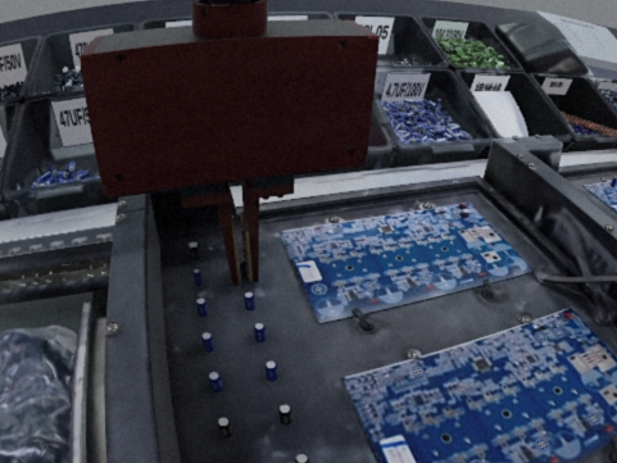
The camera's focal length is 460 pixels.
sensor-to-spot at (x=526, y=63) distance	585 millimeters
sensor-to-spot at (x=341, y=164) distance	249 millimeters
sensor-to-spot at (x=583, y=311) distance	273 millimeters
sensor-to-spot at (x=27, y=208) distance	367 millimeters
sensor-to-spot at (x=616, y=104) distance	557 millimeters
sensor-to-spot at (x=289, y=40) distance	202 millimeters
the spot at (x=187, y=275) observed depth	305 millimeters
